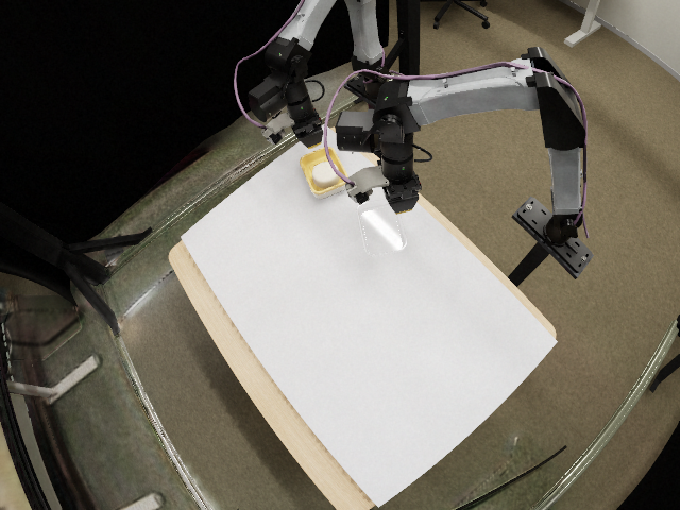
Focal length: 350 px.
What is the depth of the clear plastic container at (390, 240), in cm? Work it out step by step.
Physical size ≈ 9.6 cm
Edge pixels: (360, 231), (402, 223)
Apparent size = √((402 − 360)² + (231 − 223)²) = 43 px
Depth = focal length × physical size ÷ apparent size = 350 × 9.6 ÷ 43 = 78.1 cm
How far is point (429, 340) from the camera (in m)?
0.68
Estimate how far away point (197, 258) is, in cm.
83.1
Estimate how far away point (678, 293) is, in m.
1.12
